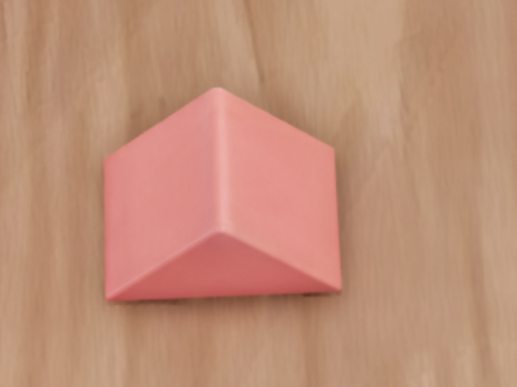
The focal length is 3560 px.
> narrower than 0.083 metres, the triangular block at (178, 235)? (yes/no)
Yes.
